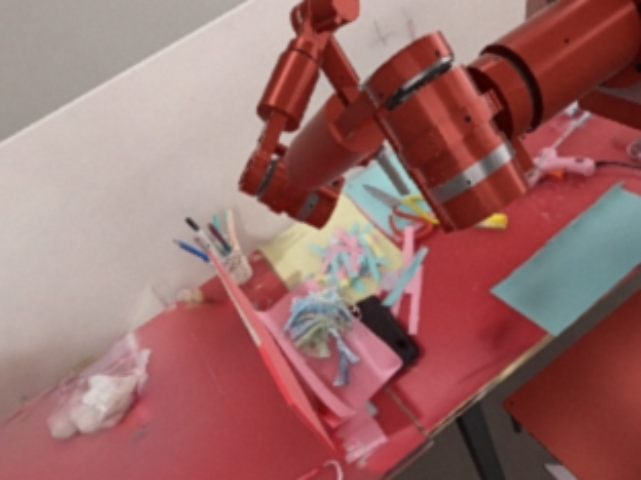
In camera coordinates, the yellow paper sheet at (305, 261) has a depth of 1.069 metres.
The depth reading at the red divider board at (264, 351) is 0.733 metres.
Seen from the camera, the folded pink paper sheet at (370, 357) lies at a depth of 0.821 metres.
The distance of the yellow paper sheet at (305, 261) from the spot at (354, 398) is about 0.351 metres.
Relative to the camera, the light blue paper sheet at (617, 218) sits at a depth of 0.839 metres.
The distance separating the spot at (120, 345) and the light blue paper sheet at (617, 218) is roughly 0.948 metres.
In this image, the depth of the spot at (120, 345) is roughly 1.103 metres.
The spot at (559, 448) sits 1.055 metres from the camera.
